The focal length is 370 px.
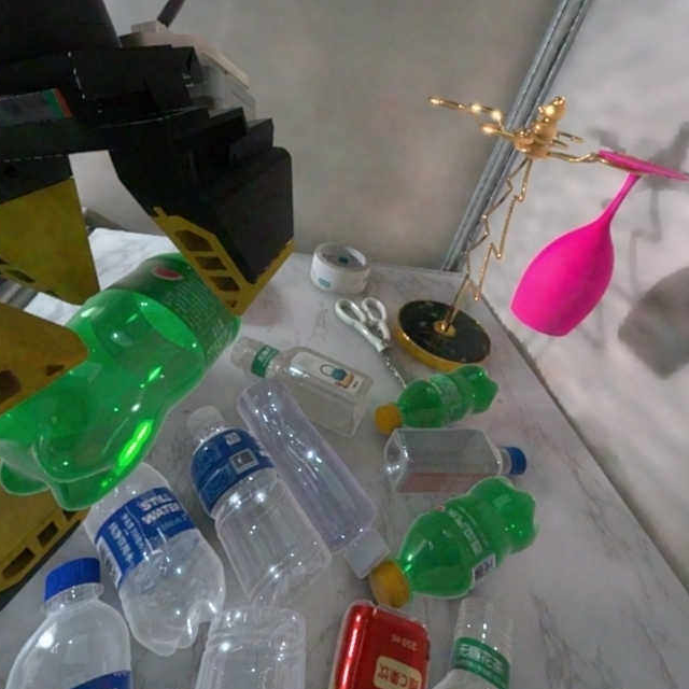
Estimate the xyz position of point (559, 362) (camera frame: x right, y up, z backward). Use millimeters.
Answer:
(319, -23, -543)

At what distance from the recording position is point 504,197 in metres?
0.454

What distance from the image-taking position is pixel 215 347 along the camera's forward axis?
0.588ft

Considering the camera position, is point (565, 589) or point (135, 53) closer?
point (135, 53)

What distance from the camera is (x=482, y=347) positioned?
0.556 meters

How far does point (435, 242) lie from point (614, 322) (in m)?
0.409

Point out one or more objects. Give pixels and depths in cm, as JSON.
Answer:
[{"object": "clear plastic bottle", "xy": [304, 367], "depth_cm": 39.2}, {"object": "pink wine glass", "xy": [543, 306], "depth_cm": 37.1}]

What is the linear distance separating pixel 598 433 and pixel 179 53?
56.9 centimetres

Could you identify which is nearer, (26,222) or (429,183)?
(26,222)

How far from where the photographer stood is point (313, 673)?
265mm

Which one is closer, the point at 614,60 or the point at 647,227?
the point at 647,227

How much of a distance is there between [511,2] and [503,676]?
0.795m

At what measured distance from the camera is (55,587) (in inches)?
9.25

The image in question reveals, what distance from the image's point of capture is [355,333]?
0.548m

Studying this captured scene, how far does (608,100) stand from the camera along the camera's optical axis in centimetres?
47.8

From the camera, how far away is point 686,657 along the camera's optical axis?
12.80 inches

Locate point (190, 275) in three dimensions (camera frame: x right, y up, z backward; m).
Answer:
(-0.074, 0.034, -0.174)

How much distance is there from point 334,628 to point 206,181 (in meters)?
0.317
